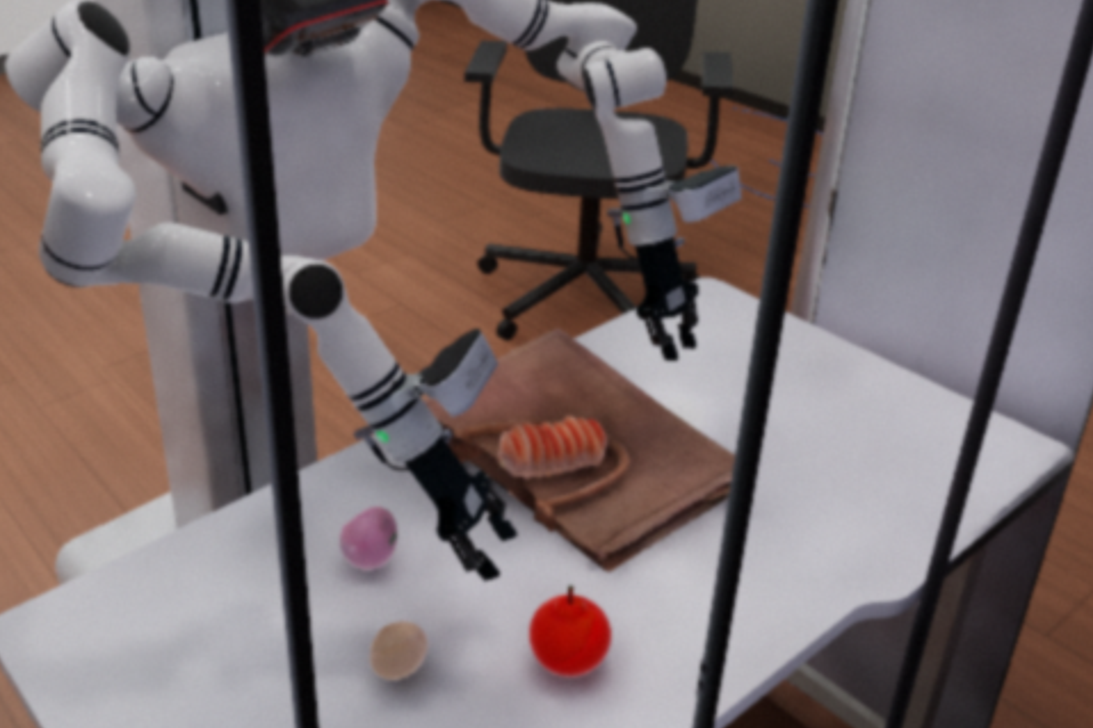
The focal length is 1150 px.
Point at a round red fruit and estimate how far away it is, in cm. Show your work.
Pixel: (562, 635)
Edge pixels: (540, 664), (597, 607)
Size in the image = √((597 - 540)² + (664 - 607)²) = 81 px
Physical size ≈ 8.0 cm
Depth = focal length · physical size / size in the image = 1150 · 8.0 / 81 = 113.6 cm
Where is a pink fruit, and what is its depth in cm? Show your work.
Pixel: (357, 537)
Edge pixels: (368, 508), (368, 570)
Size in the image = 570 - 508 = 62 px
Physical size ≈ 6.7 cm
Depth = focal length · physical size / size in the image = 1150 · 6.7 / 62 = 124.3 cm
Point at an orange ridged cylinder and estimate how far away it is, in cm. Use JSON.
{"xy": [546, 455], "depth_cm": 138.3}
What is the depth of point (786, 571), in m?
1.291
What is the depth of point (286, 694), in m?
1.154
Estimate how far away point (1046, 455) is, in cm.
146.1
